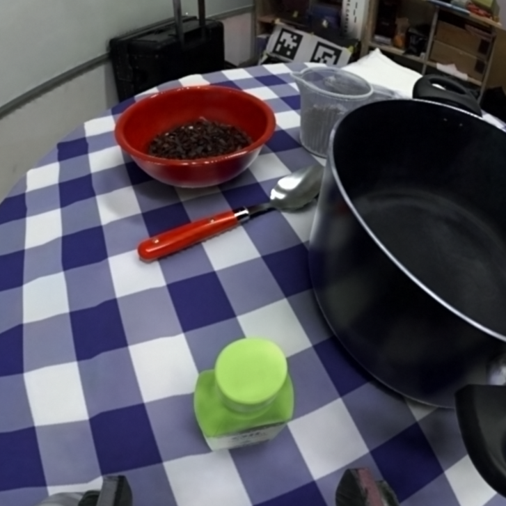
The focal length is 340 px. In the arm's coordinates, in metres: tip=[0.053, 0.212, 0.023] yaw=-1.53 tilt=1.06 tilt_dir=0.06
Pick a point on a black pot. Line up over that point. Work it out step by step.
Black pot: at (393, 248)
Going straight down, the gripper lands at: (231, 479)
Error right in the image ≈ 0.152 m
Error up in the image ≈ 0.172 m
Image right, in the arm's axes = (cos(yaw), sin(yaw)) = (cos(-1.53), sin(-1.53)) = (0.041, -0.999)
Image up, in the arm's axes = (-sin(yaw), cos(yaw)) = (0.999, 0.041)
Move = error right * image right + error up * image up = 0.152 * (0.041, -0.999) + 0.172 * (0.999, 0.041) = (0.178, -0.145) m
New position = tip + move = (0.053, 0.212) + (0.178, -0.145) = (0.231, 0.067) m
Distance to move = sqrt(0.178^2 + (-0.145)^2) = 0.230 m
Already lined up (within 0.02 m)? 0.230 >= 0.02, so no
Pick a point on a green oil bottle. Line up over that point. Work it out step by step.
Green oil bottle: at (248, 399)
Going straight down, the gripper lands at: (231, 479)
Error right in the image ≈ 0.004 m
Error up in the image ≈ 0.023 m
Image right, in the arm's axes = (cos(yaw), sin(yaw)) = (cos(-1.53), sin(-1.53)) = (0.041, -0.999)
Image up, in the arm's axes = (-sin(yaw), cos(yaw)) = (0.999, 0.041)
Move = error right * image right + error up * image up = 0.004 * (0.041, -0.999) + 0.023 * (0.999, 0.041) = (0.023, -0.003) m
New position = tip + move = (0.053, 0.212) + (0.023, -0.003) = (0.076, 0.209) m
Distance to move = sqrt(0.023^2 + (-0.003)^2) = 0.023 m
Already lined up (within 0.02 m)? 0.023 >= 0.02, so no
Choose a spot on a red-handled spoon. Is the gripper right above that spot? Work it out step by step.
Red-handled spoon: at (291, 197)
Going straight down, the gripper lands at: (231, 479)
Error right in the image ≈ 0.068 m
Error up in the image ≈ 0.240 m
Image right, in the arm's axes = (cos(yaw), sin(yaw)) = (cos(-1.53), sin(-1.53)) = (0.041, -0.999)
Image up, in the arm's axes = (-sin(yaw), cos(yaw)) = (0.999, 0.041)
Move = error right * image right + error up * image up = 0.068 * (0.041, -0.999) + 0.240 * (0.999, 0.041) = (0.243, -0.058) m
New position = tip + move = (0.053, 0.212) + (0.243, -0.058) = (0.296, 0.154) m
Distance to move = sqrt(0.243^2 + (-0.058)^2) = 0.250 m
Lined up (within 0.02 m)? 0.250 >= 0.02, so no
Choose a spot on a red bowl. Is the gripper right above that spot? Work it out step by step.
Red bowl: at (250, 116)
Going straight down, the gripper lands at: (231, 479)
Error right in the image ≈ 0.035 m
Error up in the image ≈ 0.343 m
Image right, in the arm's axes = (cos(yaw), sin(yaw)) = (cos(-1.53), sin(-1.53)) = (0.041, -0.999)
Image up, in the arm's axes = (-sin(yaw), cos(yaw)) = (0.999, 0.041)
Move = error right * image right + error up * image up = 0.035 * (0.041, -0.999) + 0.343 * (0.999, 0.041) = (0.344, -0.021) m
New position = tip + move = (0.053, 0.212) + (0.344, -0.021) = (0.397, 0.191) m
Distance to move = sqrt(0.344^2 + (-0.021)^2) = 0.345 m
Lined up (within 0.02 m)? 0.345 >= 0.02, so no
